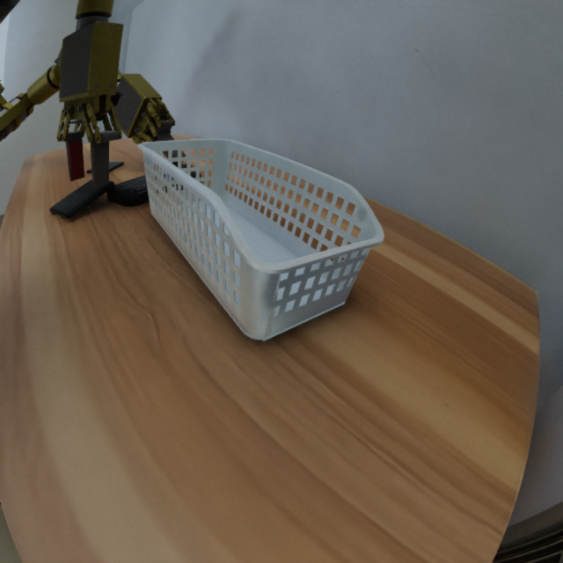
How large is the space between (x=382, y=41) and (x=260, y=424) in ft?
1.998

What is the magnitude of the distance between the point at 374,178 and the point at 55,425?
573mm

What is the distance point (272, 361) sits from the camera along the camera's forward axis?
0.173 meters

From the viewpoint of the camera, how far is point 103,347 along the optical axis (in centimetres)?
15.5

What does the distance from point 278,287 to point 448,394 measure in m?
0.140

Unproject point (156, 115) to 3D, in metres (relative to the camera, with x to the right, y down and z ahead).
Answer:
(-0.206, -0.272, 0.384)

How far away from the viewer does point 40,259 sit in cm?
21.3

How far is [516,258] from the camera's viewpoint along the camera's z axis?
1.163ft

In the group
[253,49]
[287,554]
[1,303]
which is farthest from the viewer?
[253,49]

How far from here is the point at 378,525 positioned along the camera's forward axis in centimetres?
9.4

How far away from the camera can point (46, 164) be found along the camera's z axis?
510mm

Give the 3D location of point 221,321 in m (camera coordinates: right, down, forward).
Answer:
(-0.042, 0.028, 0.195)

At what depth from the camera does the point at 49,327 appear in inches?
6.10

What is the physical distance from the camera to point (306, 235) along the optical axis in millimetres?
333

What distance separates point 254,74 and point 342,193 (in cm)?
63.7

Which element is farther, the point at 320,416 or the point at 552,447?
the point at 552,447

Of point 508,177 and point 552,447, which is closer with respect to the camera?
point 552,447
